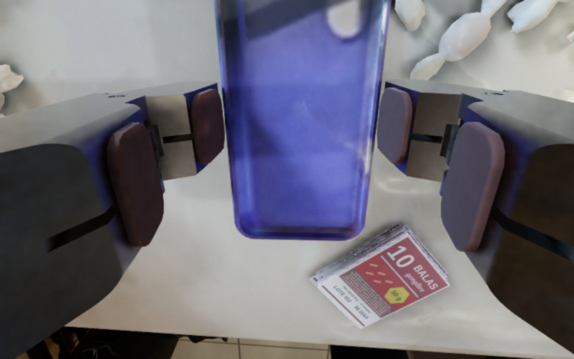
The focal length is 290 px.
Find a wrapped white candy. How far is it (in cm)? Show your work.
Location: (473, 34)
Edges: (448, 29), (470, 51)
Size in pixels = √((470 − 448)² + (51 − 29)²) = 31 px
Actual size ≈ 2.0 cm
Depth = focal length × actual size / size in pixels = 290 × 2.0 / 31 = 18.7 cm
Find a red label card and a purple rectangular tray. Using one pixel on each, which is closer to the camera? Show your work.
Red label card: pixel (368, 292), depth ≈ 25.8 cm
Purple rectangular tray: pixel (327, 52), depth ≈ 14.4 cm
Compare the depths: 14.4 < 25.8
Answer: purple rectangular tray
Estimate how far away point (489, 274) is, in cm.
6.3
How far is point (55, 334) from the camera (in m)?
0.817
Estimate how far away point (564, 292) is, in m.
0.051
